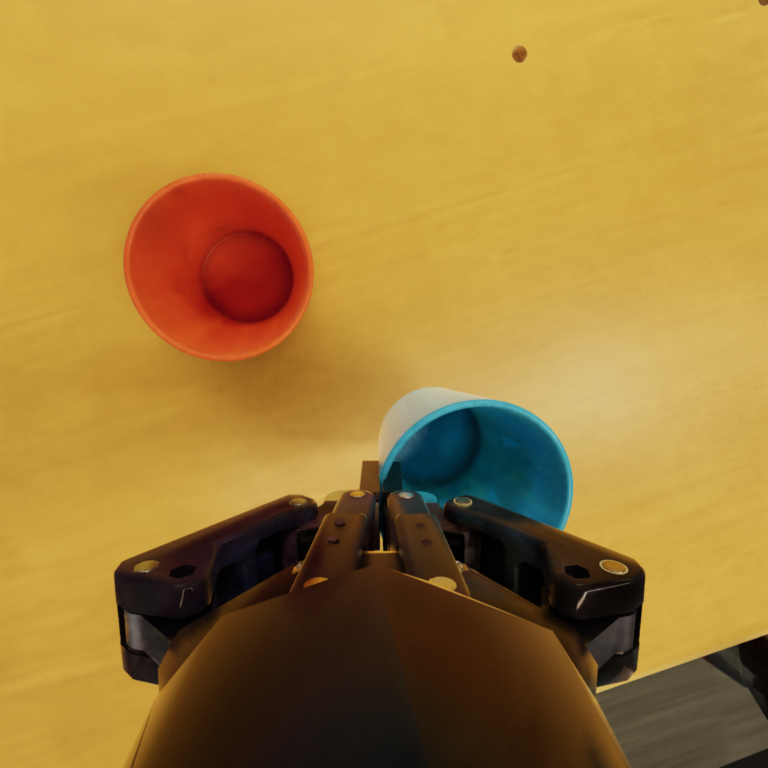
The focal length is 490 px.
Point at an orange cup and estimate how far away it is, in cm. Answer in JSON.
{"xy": [224, 270], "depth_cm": 28.2}
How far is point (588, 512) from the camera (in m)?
0.35
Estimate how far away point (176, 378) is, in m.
0.29
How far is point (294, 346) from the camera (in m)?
0.30
